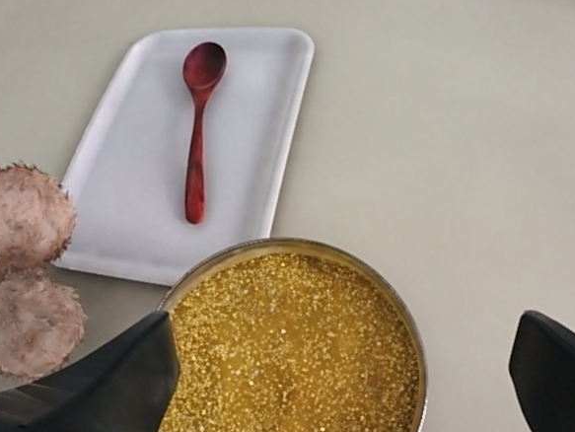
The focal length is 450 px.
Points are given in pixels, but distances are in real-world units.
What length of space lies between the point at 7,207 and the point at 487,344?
11.77 inches

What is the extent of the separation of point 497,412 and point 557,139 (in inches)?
9.12

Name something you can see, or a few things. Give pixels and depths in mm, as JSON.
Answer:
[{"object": "reddish-brown wooden spoon", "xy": [203, 78], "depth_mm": 391}, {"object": "golden granules", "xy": [293, 382], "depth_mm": 215}]

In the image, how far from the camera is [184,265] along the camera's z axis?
0.316 meters

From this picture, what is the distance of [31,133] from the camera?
0.414m

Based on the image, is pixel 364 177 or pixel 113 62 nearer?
pixel 364 177

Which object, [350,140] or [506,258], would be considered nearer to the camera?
[506,258]

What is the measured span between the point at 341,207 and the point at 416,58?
17.1 cm

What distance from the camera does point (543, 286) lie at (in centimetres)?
27.3

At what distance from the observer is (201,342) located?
0.230 meters

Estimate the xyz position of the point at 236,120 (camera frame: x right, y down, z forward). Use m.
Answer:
(-0.044, -0.080, 0.370)

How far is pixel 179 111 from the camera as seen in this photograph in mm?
385

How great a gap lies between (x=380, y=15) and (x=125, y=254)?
12.94 inches

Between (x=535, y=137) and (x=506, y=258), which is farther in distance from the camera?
(x=535, y=137)

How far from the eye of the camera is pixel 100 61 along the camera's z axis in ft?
1.460

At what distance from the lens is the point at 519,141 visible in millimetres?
329

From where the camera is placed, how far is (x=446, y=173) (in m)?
0.324

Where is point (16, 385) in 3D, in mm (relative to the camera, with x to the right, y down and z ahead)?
(-222, 127, 295)
